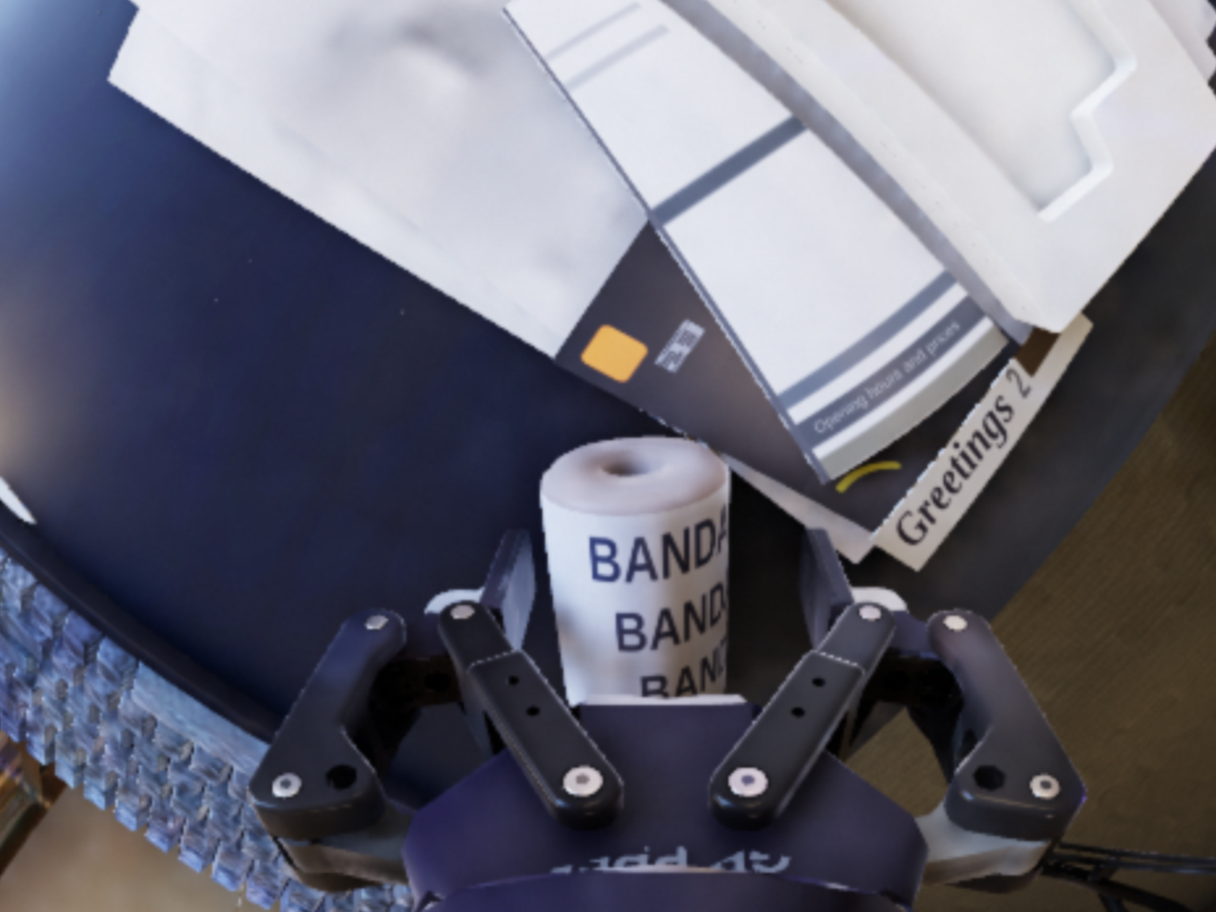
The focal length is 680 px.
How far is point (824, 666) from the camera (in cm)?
11.7
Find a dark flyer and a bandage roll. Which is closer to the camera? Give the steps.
Dark flyer: at (677, 365), depth ≈ 17.5 cm
Bandage roll: at (646, 528), depth ≈ 14.6 cm
Compare the depths: 14.6 < 17.5
Closer: bandage roll
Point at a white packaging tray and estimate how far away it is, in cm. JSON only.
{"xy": [1036, 79], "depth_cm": 14.0}
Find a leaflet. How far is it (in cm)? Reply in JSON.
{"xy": [682, 114], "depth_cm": 15.1}
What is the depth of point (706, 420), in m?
0.180
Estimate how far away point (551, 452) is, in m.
0.188
